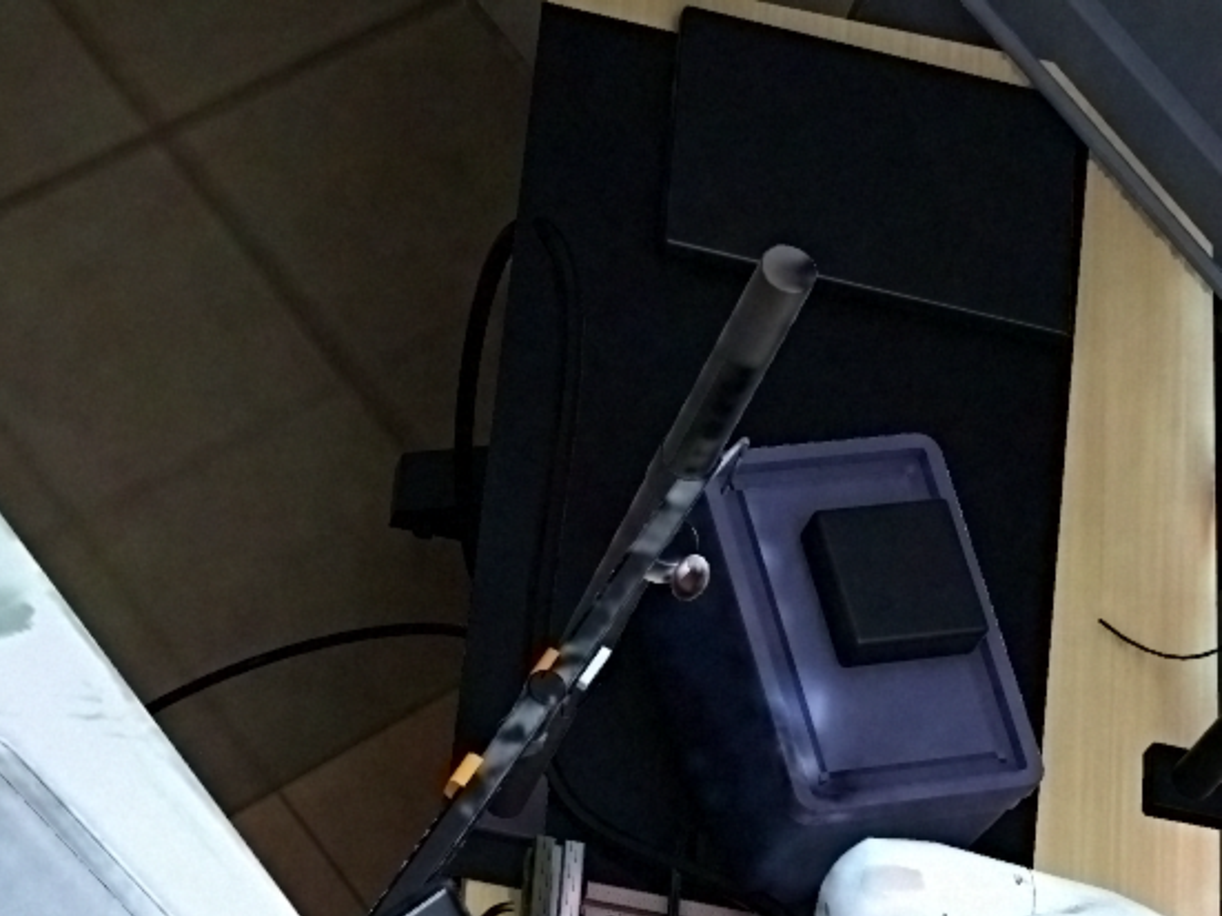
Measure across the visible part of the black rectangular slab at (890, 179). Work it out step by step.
Real size ≈ 36.1 cm
Opposite edges: (670, 129), (1073, 222)
Apparent size = √((1073 - 670)² + (222 - 129)²) = 414 px
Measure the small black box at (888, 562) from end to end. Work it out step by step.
Real size ≈ 12.0 cm
Opposite edges: (870, 503), (918, 659)
Apparent size = √((918 - 870)² + (659 - 503)²) = 163 px
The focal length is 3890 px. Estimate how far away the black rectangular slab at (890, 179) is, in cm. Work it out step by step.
Distance = focal length × real size / apparent size = 3890 × 36.1 / 414 = 339.2 cm
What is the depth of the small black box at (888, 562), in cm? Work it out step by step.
Distance = focal length × real size / apparent size = 3890 × 12.0 / 163 = 286.4 cm
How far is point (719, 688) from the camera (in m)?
2.896
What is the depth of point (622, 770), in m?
3.013
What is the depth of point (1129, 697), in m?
3.158
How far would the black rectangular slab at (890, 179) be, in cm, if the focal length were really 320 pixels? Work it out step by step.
Distance = focal length × real size / apparent size = 320 × 36.1 / 414 = 27.9 cm
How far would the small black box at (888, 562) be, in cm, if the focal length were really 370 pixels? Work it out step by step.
Distance = focal length × real size / apparent size = 370 × 12.0 / 163 = 27.2 cm
